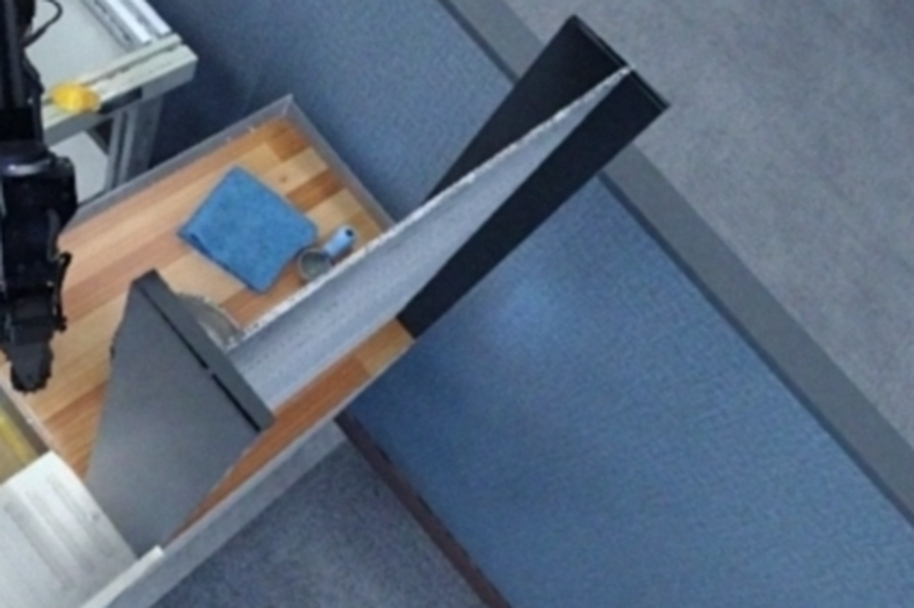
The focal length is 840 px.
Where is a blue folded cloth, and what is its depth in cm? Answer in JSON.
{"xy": [263, 230], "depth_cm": 86.6}
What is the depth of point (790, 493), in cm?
79.6
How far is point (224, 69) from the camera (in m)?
1.105
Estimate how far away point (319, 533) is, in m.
1.328
